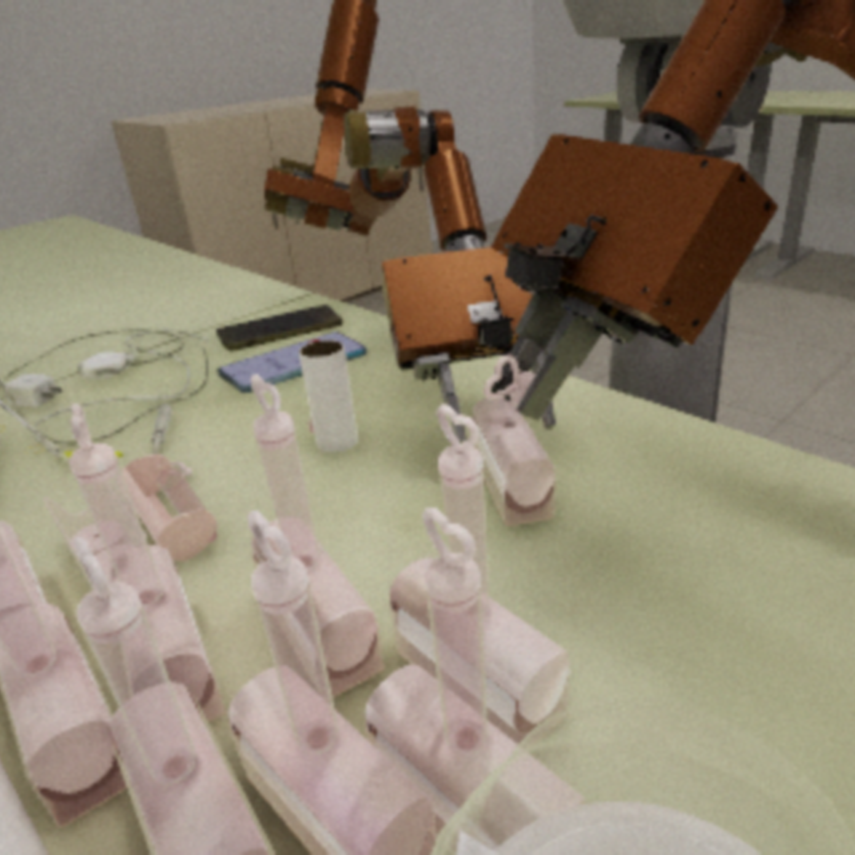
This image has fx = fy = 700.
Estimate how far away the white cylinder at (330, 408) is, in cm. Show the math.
Actual size ≈ 10.5 cm
Opposite edges: (320, 342), (338, 451)
Size in the image = √((338 - 320)² + (451 - 342)²) = 110 px
Distance from the camera = focal length × actual size / size in the image = 700 × 10.5 / 110 = 66.8 cm
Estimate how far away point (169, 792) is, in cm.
31.4
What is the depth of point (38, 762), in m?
0.342
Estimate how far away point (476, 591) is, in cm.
27.4
